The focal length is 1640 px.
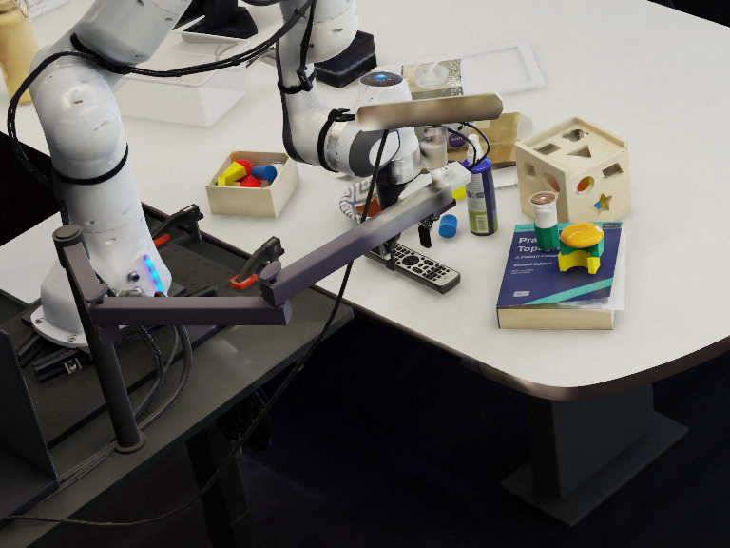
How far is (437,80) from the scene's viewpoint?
296.4cm

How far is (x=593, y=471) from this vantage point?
339.5 cm

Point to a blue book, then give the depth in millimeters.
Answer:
[575,293], 2582 millimeters

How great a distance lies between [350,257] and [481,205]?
3.143ft

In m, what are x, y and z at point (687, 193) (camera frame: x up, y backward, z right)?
(0.141, -2.872, 0.566)

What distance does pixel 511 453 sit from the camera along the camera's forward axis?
11.523 ft

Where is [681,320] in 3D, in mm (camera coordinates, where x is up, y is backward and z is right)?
(-73, -2579, 498)

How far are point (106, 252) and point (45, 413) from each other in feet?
0.836

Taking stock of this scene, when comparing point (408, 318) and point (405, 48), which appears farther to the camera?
point (405, 48)

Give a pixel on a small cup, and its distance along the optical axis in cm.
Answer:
[543, 204], 265.6 cm

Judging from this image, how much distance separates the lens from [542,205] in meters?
2.654

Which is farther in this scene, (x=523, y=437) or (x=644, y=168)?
(x=523, y=437)

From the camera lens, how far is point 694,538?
126.98 inches

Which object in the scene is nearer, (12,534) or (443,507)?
(12,534)

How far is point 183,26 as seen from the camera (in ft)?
12.301

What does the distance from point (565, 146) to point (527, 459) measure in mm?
916

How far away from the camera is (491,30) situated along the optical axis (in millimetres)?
3501

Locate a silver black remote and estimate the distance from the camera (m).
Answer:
[430,279], 2.734 m

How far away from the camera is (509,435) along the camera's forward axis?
3562 mm

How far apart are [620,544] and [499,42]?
3.504 ft
